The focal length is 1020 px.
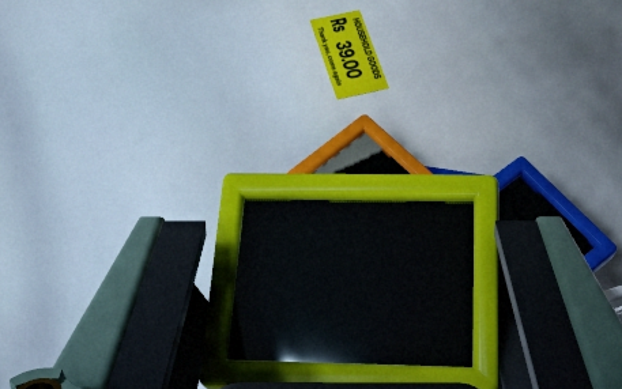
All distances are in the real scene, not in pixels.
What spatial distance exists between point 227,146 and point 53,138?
2.20 inches

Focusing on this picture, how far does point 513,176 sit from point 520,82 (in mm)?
47

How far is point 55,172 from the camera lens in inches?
12.76

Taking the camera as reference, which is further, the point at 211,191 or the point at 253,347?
the point at 211,191

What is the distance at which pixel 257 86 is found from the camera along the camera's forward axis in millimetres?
341

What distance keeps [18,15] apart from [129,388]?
24.2 cm

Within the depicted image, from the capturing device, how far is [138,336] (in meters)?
0.154

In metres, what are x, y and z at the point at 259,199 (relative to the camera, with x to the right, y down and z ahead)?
(-0.010, 0.001, 0.196)

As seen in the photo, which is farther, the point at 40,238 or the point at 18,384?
the point at 40,238

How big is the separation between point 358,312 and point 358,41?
0.181 metres

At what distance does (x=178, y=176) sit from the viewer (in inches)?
12.74

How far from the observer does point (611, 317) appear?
15.4 cm

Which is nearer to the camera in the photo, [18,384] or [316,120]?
[18,384]

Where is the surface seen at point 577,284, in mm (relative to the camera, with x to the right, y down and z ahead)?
(43, 14, 162)

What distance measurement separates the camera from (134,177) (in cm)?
32.3

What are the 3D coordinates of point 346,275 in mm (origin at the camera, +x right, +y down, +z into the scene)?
(6, 15, 187)

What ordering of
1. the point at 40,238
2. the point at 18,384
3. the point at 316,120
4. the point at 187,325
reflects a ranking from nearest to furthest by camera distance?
the point at 18,384 < the point at 187,325 < the point at 40,238 < the point at 316,120

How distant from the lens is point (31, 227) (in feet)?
1.032

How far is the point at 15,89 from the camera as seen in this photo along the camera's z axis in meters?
0.340

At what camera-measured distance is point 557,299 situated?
16.0 cm

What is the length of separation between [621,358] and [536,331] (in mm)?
13

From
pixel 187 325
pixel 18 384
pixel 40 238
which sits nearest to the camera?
pixel 18 384
